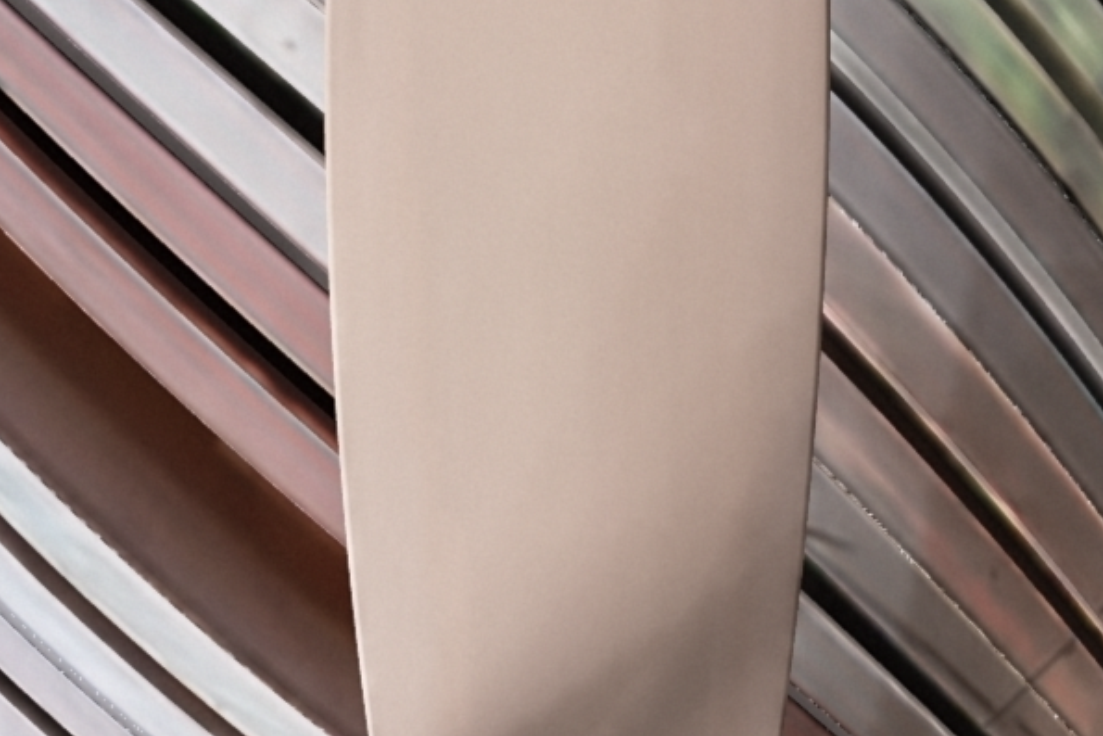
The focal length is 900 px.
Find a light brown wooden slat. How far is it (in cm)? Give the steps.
Pixel: (640, 469)
Edge pixels: (343, 491), (810, 491)
Size in pixels = 810 - 343 = 467 px
Physical size: about 5.3 cm
Distance = focal length * physical size / size in pixels = 900 * 5.3 / 467 = 10.2 cm
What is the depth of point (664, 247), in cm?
9.1
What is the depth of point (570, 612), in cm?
10.4
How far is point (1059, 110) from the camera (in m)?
0.148
